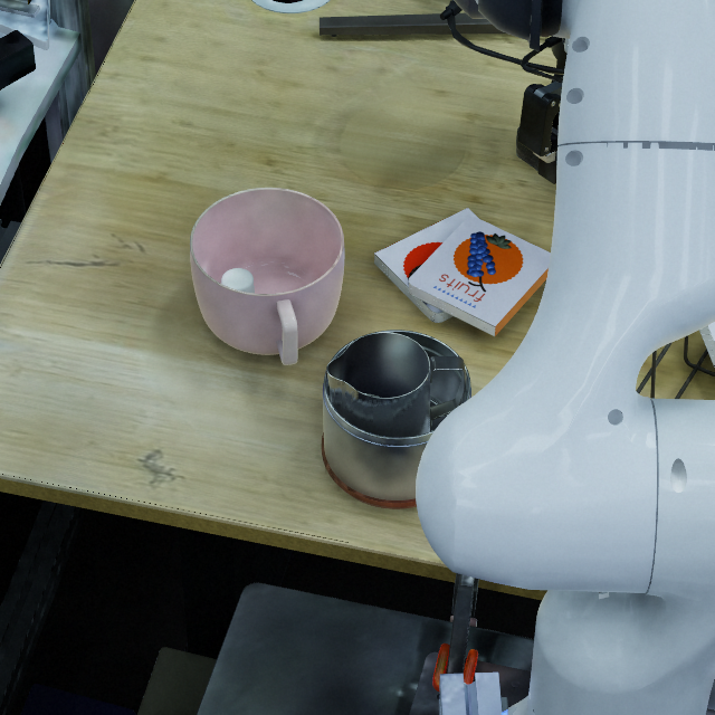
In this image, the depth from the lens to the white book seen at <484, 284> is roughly 1.86 m.
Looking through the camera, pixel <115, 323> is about 1.86 m away.
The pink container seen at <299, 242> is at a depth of 1.88 m.
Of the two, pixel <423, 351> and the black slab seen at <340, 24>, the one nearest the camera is pixel <423, 351>.
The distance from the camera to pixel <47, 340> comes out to 1.85 m.
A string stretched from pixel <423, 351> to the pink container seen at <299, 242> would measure 0.23 m.
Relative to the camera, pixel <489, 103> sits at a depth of 2.06 m.
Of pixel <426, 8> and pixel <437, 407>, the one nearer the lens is pixel <437, 407>.
